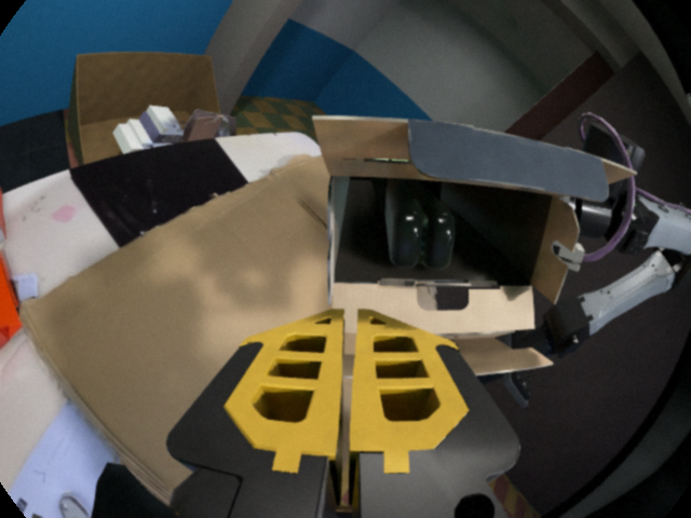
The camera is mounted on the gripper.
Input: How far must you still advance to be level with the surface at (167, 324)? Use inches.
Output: 5.0 inches
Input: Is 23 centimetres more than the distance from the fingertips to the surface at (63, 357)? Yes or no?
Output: No
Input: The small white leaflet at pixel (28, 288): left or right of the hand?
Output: Left
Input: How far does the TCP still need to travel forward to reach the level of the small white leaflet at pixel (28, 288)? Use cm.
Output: 5.1 centimetres
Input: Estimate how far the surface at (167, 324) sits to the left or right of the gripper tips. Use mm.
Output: 229 millimetres to the left
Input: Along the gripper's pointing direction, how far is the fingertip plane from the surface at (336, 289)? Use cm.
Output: 4.9 centimetres
